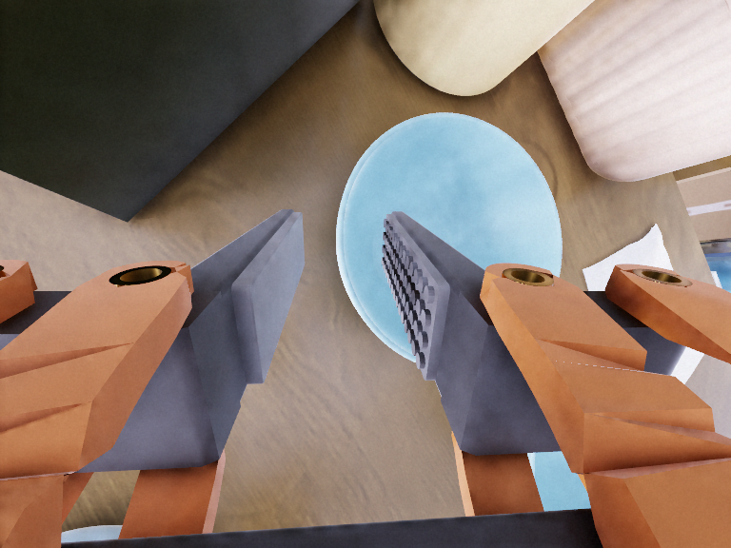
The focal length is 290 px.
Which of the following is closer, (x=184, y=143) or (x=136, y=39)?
(x=136, y=39)

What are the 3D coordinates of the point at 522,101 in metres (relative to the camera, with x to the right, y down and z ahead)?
(0.142, -0.157, 0.263)

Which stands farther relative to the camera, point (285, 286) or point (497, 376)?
point (285, 286)

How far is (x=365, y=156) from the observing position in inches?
5.66

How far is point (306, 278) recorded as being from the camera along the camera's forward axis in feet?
0.667

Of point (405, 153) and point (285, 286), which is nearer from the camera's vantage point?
point (285, 286)

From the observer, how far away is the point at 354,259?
19.3cm

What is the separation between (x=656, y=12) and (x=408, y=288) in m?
0.277

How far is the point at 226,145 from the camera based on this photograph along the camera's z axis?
0.625 feet

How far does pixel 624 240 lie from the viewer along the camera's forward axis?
0.298 m

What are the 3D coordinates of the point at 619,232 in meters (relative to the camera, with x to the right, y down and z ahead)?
(0.259, -0.042, 0.296)

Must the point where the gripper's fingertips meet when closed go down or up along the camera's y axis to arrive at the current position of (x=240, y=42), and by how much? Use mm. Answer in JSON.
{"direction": "up", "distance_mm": 101}

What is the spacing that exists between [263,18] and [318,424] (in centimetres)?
24.1

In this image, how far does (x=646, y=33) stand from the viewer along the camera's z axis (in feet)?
0.641

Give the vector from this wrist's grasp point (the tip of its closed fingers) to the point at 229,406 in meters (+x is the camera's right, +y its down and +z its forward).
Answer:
(-0.013, 0.033, -0.062)

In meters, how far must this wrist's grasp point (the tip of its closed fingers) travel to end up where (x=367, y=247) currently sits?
0.102

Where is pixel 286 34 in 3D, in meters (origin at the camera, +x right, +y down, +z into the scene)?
(-0.046, -0.141, 0.171)

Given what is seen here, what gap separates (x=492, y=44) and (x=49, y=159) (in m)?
0.236

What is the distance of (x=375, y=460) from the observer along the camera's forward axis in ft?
0.704

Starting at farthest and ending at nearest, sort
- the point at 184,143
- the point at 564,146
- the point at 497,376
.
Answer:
1. the point at 564,146
2. the point at 184,143
3. the point at 497,376

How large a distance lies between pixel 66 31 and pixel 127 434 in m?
0.110

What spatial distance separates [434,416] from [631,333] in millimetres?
221

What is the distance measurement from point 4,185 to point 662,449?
26.3cm

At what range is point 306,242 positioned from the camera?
0.204 m

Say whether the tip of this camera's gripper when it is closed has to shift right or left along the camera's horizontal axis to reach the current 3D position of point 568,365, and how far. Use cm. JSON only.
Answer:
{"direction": "right", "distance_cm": 2.3}

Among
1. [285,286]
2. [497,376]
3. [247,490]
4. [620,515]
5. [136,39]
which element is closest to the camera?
[620,515]

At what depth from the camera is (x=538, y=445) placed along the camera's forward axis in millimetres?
43
